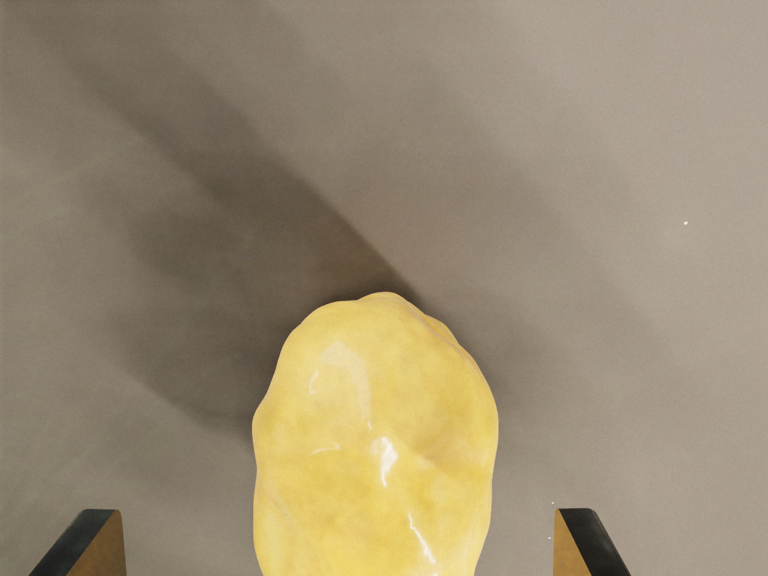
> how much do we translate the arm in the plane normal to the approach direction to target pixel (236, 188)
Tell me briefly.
About 29 mm left and 71 mm up.
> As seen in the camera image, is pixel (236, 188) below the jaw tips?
No.
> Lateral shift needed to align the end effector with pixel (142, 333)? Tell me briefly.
61 mm left, roughly.
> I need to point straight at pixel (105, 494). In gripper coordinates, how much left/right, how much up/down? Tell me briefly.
Move the gripper 86 mm left and 34 mm down.
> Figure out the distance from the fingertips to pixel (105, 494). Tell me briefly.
127 mm in a straight line.
